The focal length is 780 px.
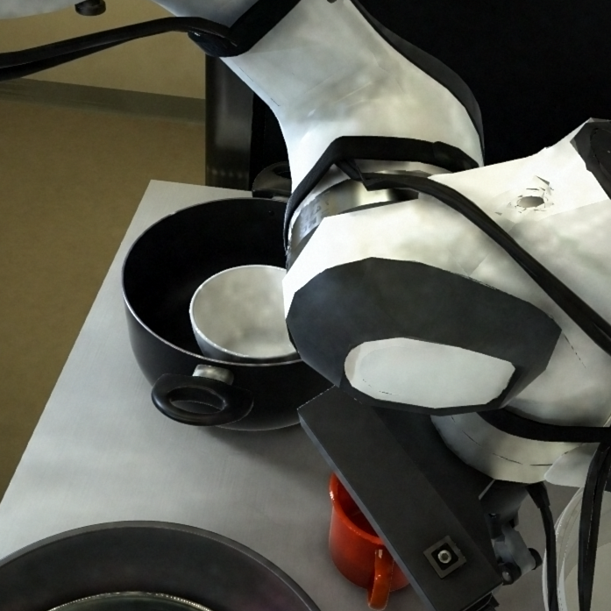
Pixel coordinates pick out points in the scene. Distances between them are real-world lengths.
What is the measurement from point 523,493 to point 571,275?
7.14 inches

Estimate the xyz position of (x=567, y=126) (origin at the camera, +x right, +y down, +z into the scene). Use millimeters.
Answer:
(331, -226, 988)

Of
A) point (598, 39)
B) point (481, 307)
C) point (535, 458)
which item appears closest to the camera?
point (481, 307)

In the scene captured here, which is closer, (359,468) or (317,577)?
(359,468)

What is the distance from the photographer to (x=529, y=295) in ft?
1.000

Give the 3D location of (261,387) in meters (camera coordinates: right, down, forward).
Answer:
(-0.037, 0.070, 0.658)

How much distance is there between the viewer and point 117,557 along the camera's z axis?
585mm

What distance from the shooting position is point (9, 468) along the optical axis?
1.746 m

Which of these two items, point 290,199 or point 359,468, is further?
point 359,468

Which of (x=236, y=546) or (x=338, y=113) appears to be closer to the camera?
(x=338, y=113)

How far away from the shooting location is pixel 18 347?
202.4 centimetres

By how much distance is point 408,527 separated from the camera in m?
0.381

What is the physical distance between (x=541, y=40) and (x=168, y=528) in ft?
2.297

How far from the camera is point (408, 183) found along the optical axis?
1.016 feet

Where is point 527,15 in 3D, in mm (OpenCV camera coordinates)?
(256, -335, 902)

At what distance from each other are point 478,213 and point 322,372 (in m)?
0.093

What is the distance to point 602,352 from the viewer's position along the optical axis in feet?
1.051

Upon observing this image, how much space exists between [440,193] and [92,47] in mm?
145

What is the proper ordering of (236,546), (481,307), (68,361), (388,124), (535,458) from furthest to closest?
(68,361), (236,546), (535,458), (388,124), (481,307)

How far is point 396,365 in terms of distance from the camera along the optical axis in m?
0.315

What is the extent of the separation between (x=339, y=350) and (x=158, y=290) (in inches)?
21.11

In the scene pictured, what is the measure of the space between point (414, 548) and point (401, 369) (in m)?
0.110

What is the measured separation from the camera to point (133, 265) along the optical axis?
753 mm
